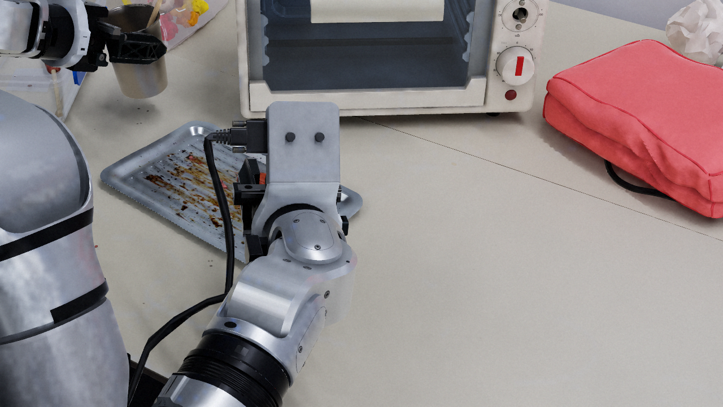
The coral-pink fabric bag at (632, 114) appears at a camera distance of 35.6 inches.
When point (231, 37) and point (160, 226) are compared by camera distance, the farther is point (231, 37).
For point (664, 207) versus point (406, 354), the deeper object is point (664, 207).
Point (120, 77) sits 37.7 inches from the camera.
